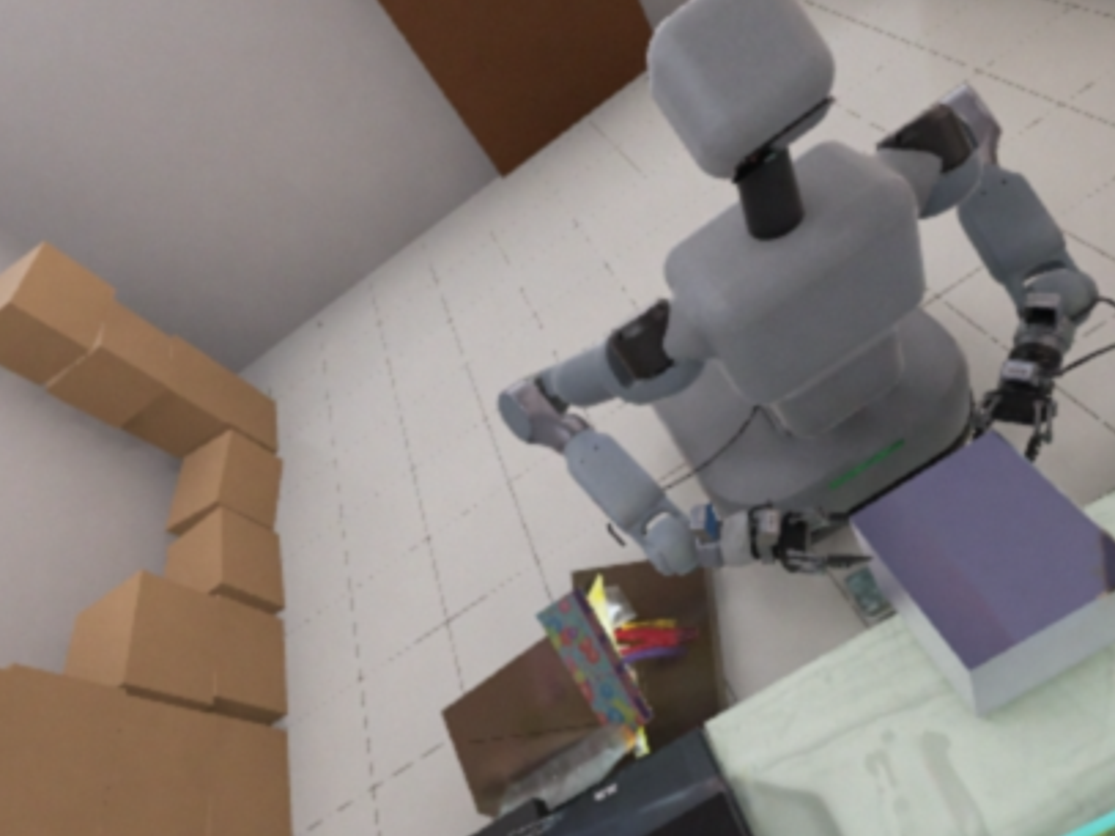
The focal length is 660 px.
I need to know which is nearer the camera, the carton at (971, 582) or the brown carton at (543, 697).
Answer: the carton
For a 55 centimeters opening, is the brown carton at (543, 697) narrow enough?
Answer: yep
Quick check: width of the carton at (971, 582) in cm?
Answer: 28.7 centimeters
